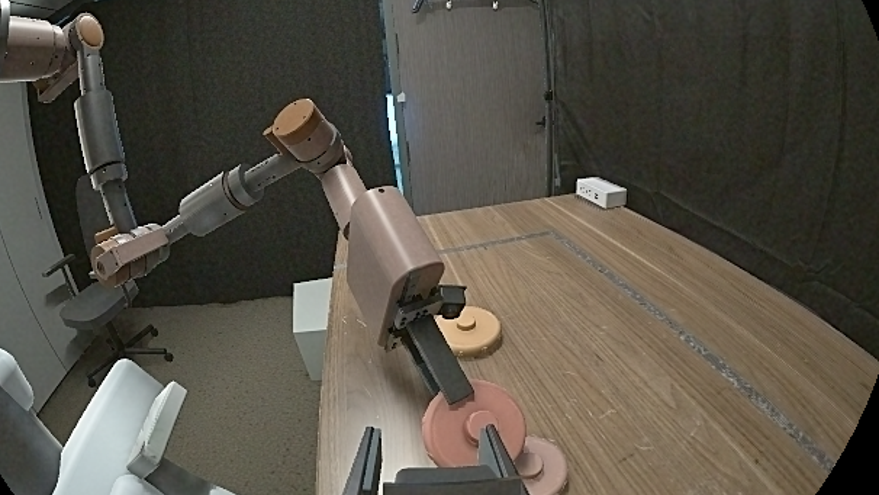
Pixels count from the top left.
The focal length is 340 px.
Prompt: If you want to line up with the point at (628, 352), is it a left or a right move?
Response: Easy: right.

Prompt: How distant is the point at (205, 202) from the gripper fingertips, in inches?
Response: Close to 14.8 inches.

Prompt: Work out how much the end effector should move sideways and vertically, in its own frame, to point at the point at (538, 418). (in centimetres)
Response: The gripper should go 11.8 centimetres right and 9.5 centimetres down.

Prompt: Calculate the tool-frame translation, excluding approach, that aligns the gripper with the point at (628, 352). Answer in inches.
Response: Aligning the claw with the point at (628, 352) in the end effector's frame takes 10.2 inches right and 2.4 inches down.

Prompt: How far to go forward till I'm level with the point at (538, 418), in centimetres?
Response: 15.0 centimetres along the approach axis.

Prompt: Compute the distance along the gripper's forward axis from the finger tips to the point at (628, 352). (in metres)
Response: Roughly 0.205 metres.

